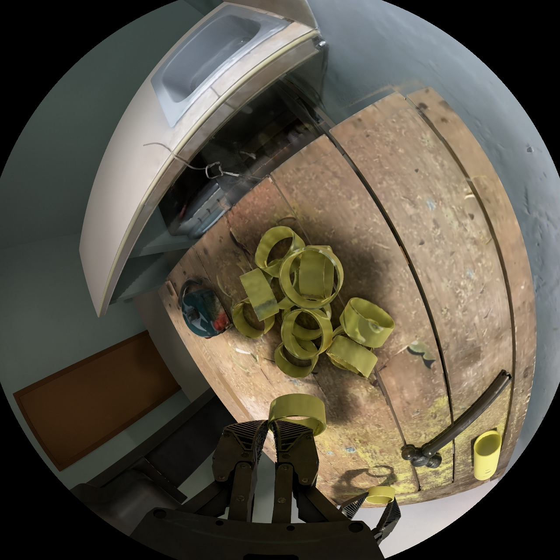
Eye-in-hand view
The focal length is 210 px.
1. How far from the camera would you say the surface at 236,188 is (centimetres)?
93.2 cm
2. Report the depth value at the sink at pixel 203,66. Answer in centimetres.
46.2 cm
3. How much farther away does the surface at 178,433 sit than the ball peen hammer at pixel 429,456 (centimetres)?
29.3 cm
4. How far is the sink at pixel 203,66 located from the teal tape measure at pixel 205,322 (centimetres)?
96.8 cm
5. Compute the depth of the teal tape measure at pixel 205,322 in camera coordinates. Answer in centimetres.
27.2 cm
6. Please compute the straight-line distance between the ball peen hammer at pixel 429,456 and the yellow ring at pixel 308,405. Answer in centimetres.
26.8 cm
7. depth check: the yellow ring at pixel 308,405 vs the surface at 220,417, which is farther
the surface at 220,417
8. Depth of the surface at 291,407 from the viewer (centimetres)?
14.3 cm
